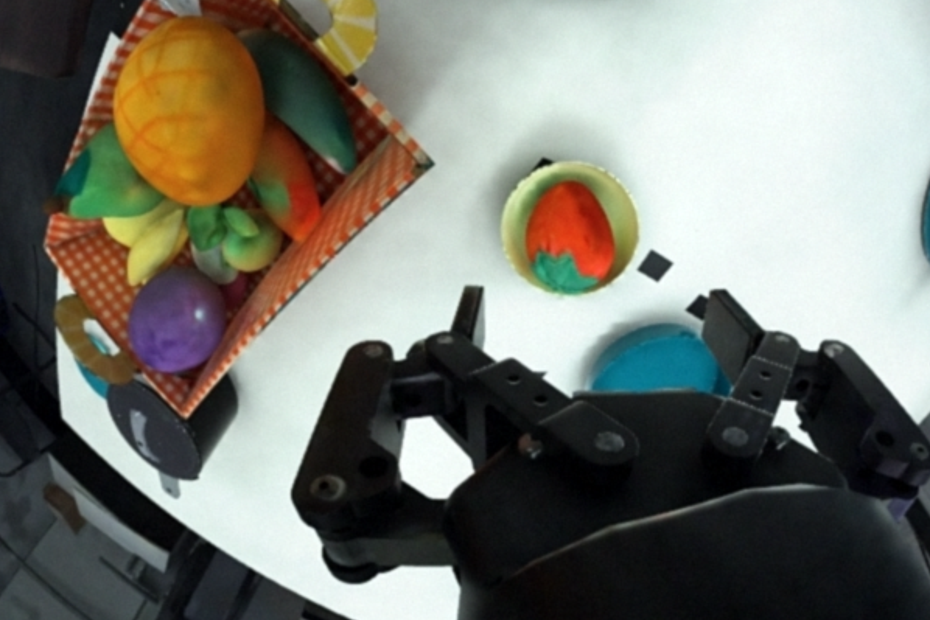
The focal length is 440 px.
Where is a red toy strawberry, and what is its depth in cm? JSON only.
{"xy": [563, 258], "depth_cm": 23.0}
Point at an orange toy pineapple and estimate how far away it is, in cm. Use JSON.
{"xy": [193, 117], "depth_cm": 14.4}
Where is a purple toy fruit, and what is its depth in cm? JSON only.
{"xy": [174, 300], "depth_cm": 21.9}
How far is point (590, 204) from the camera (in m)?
0.24
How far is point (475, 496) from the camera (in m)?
0.07
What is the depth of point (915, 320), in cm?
29.7
